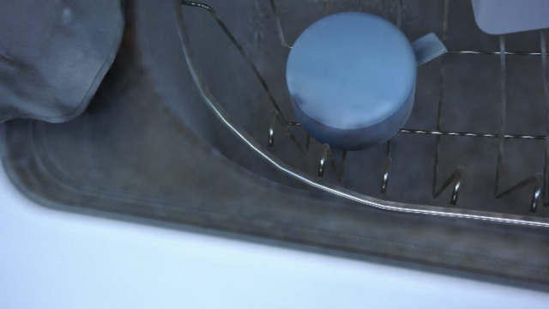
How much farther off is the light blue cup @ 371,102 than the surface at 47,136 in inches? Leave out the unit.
3.0
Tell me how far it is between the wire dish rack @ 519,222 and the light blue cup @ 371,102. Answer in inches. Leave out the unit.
5.0
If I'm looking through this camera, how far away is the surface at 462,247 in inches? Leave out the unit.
9.4
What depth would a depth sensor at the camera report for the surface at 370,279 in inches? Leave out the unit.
8.9
